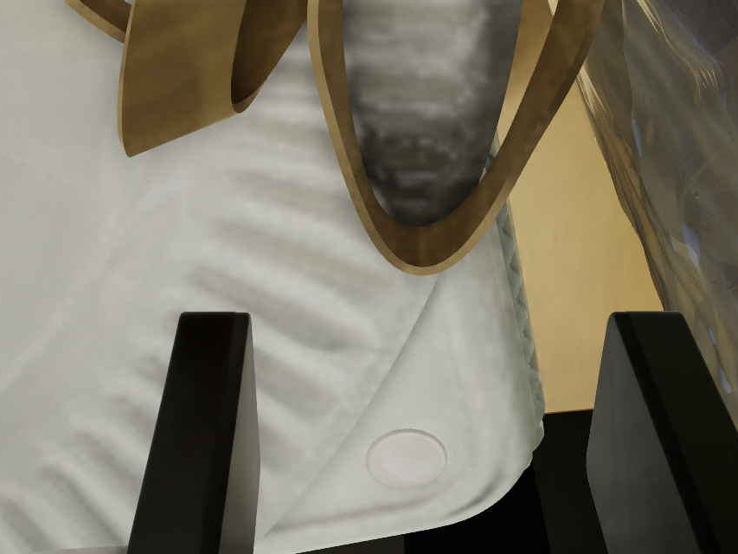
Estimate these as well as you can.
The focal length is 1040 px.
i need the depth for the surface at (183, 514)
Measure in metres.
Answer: 0.077 meters.
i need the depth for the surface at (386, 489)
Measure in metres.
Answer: 0.166 meters.
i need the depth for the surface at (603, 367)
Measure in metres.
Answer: 0.104 meters.
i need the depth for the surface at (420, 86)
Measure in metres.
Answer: 0.125 meters.
